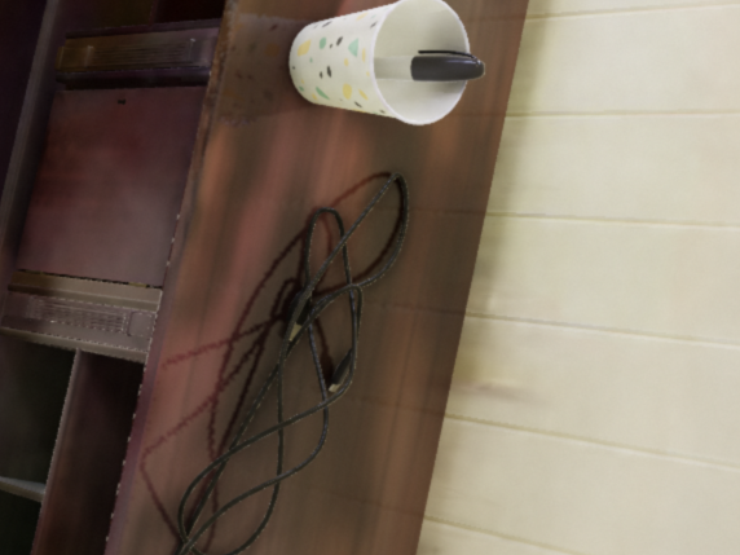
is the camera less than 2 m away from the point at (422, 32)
Yes.

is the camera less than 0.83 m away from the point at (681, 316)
No.

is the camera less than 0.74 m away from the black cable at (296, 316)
No.

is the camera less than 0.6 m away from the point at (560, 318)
No.

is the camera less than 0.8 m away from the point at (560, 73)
No.

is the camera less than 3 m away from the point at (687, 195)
Yes.

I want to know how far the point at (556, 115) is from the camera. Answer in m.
1.44 m.

